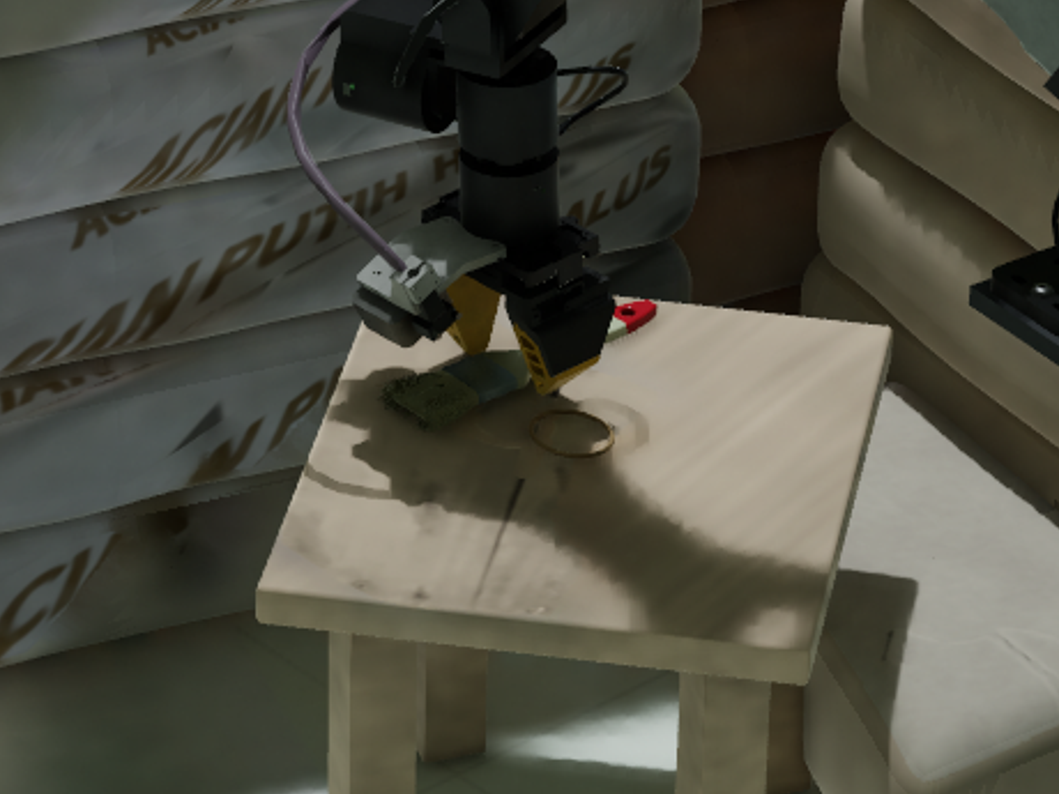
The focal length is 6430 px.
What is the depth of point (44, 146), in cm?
375.2
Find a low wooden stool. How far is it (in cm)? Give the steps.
Position in the image: (376, 565)
Opposite edges: (255, 614), (810, 678)
Apparent size = √((810 - 255)² + (678 - 614)²) = 559 px
Real size ≈ 31.0 cm
Distance = focal length · real size / apparent size = 6430 · 31.0 / 559 = 356.6 cm
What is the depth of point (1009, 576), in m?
3.90
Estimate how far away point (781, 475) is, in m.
3.68
